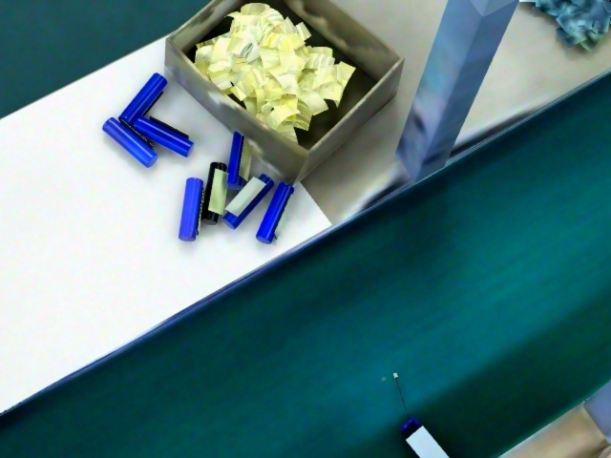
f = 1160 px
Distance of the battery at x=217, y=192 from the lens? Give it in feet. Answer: 4.1 feet
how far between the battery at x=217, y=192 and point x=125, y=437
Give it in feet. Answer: 0.9 feet
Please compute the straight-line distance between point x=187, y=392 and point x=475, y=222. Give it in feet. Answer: 1.2 feet
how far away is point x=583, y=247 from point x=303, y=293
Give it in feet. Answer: 1.0 feet
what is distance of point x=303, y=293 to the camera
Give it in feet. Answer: 4.0 feet
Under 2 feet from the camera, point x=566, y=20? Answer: no
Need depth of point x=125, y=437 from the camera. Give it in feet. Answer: 3.8 feet
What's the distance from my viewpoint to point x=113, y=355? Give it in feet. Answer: 3.9 feet
